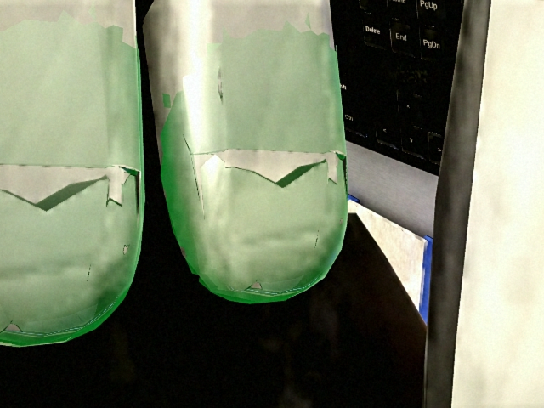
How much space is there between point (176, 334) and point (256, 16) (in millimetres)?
40

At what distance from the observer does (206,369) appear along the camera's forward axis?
0.087 m

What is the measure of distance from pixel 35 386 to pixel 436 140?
1.071ft

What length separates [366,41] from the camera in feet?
1.273

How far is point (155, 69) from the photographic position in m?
0.069

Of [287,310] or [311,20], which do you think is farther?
[287,310]

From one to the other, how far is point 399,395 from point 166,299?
0.101ft

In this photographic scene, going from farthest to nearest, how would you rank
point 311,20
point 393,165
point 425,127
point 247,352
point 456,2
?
point 393,165 → point 425,127 → point 456,2 → point 247,352 → point 311,20

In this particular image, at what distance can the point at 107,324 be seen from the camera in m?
0.088

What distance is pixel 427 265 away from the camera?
44.6 centimetres

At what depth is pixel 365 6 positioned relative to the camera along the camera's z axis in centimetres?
37.7

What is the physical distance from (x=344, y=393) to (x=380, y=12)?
30.8cm

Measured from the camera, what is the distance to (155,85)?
0.069 meters

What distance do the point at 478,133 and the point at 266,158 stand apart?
2.0 cm

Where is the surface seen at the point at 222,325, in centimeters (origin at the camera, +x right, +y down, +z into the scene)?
(-0.6, 1.5, 9.2)

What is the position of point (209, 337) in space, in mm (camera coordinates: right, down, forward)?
(-7, 16, 91)

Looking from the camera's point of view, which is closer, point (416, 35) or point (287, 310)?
point (287, 310)

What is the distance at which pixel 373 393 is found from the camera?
0.091 metres

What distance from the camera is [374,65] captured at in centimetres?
39.9

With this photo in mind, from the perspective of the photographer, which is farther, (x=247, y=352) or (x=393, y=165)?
(x=393, y=165)

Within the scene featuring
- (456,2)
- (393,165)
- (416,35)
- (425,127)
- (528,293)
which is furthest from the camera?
(393,165)

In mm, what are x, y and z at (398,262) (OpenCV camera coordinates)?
(76, 35, 461)
